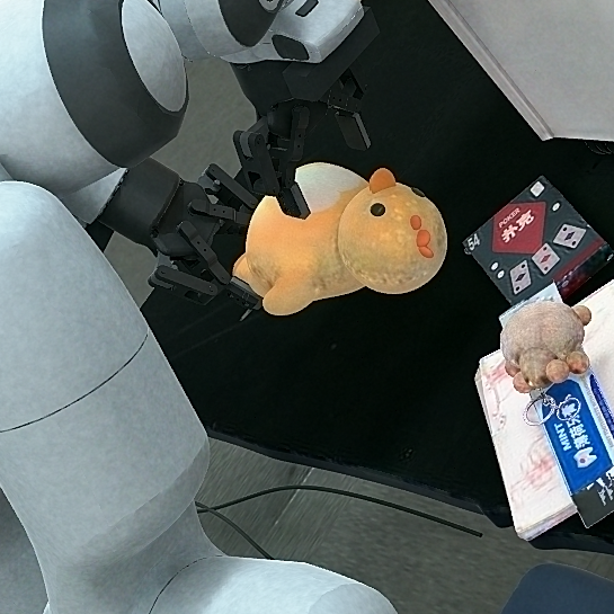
Input: how far away is the yellow plush toy @ (x=353, y=254) from the camera in this shot
(in m)
Output: about 1.60 m
Input: How far is the plush keychain @ (x=558, y=336) from where the picture was taken? (in m)
Output: about 1.47 m
Input: Is the point at (x=424, y=259) farther from the camera than the point at (x=95, y=437)? (Y/N)
Output: Y
